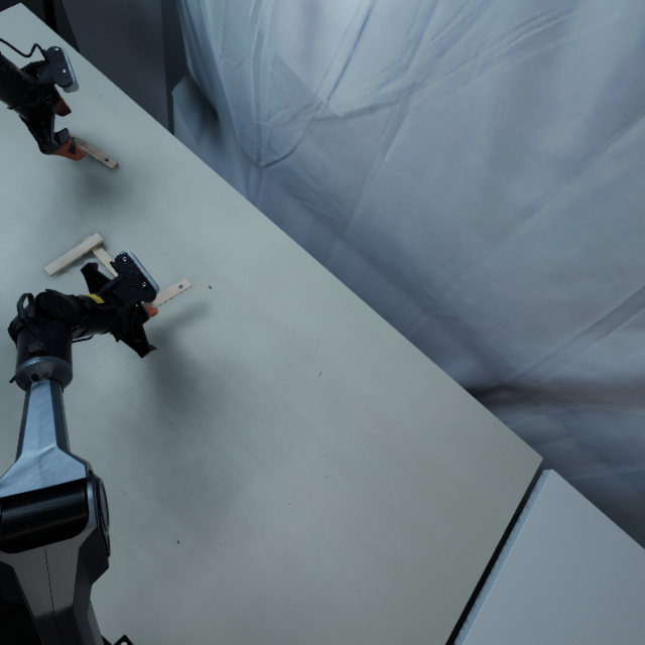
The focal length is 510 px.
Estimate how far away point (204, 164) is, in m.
1.04
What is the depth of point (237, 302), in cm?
95.6
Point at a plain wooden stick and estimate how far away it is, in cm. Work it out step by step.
Location: (55, 268)
Opposite edges: (47, 272), (100, 236)
Size in pixels = √((100 - 47)² + (272 - 236)²) = 64 px
Actual size ≈ 10.7 cm
Depth = focal length · actual size / size in pixels = 510 · 10.7 / 64 = 85.3 cm
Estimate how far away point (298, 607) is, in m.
0.81
